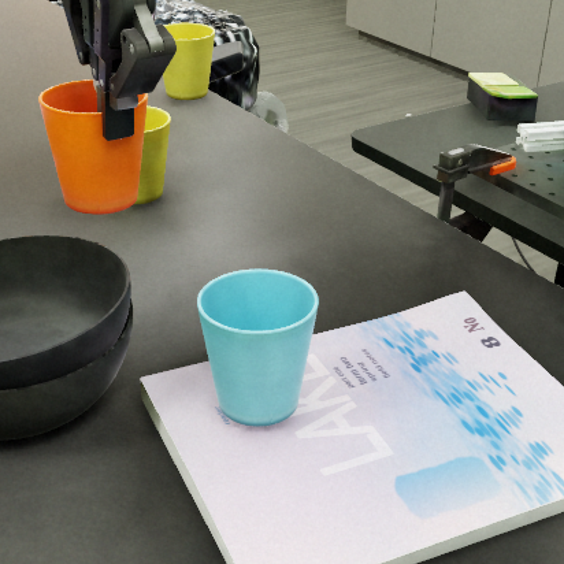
- the blue cup near 270,333 camera range: 567mm
- the white book near 362,478 z-depth: 590mm
- d(the dark grey box near 519,106, point 129,436): 684mm
- viewer distance to the dark grey box near 519,106: 1111mm
- nearer to lens (the orange cup near 99,164 / point 181,122): the orange cup near 99,164
- d(the orange cup near 99,164, the blue cup near 270,333): 193mm
- depth to point 508,288: 828mm
- straight-line distance the white book near 362,478 to point 508,288: 305mm
